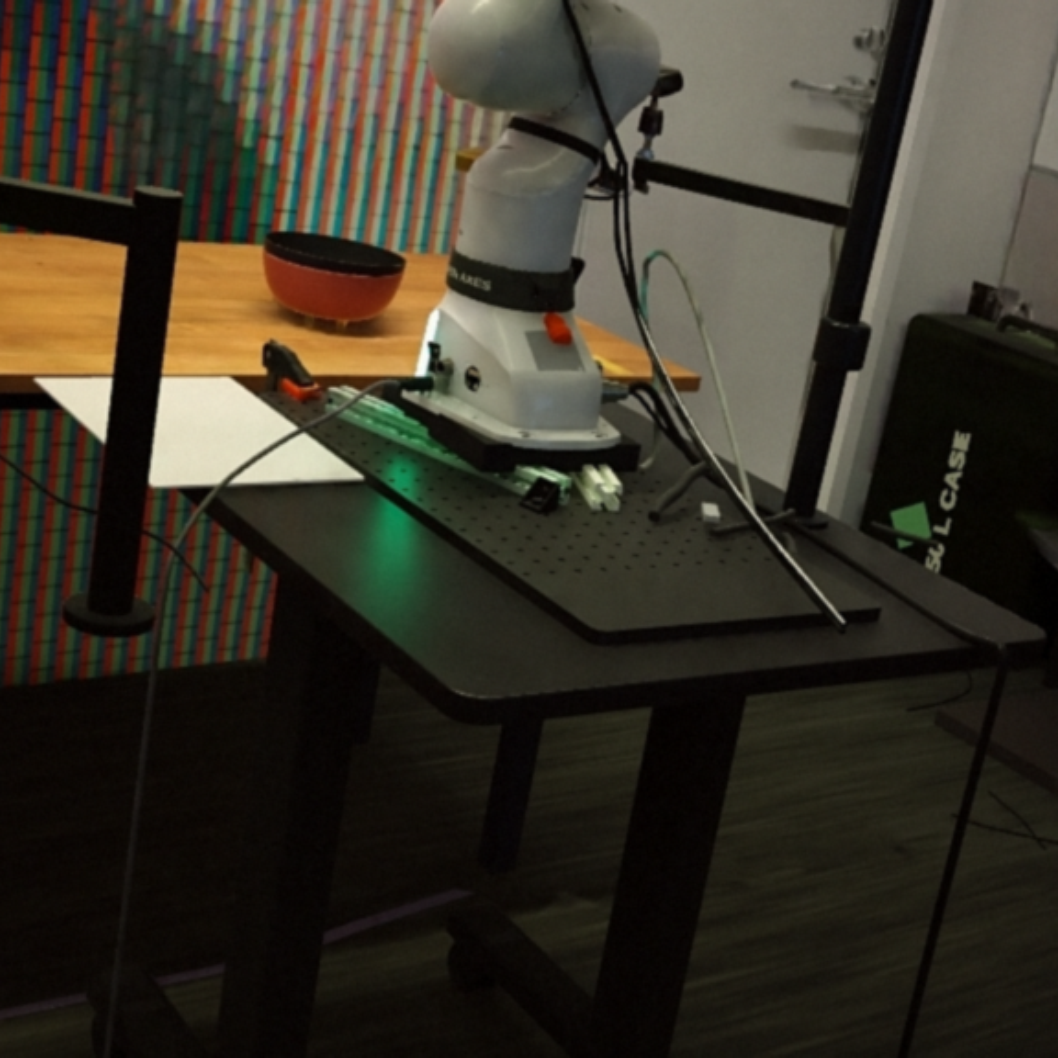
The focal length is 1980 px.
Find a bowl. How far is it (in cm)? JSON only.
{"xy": [318, 247], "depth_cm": 242.2}
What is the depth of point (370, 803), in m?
2.813
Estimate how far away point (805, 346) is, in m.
4.076
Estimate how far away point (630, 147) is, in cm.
361.0
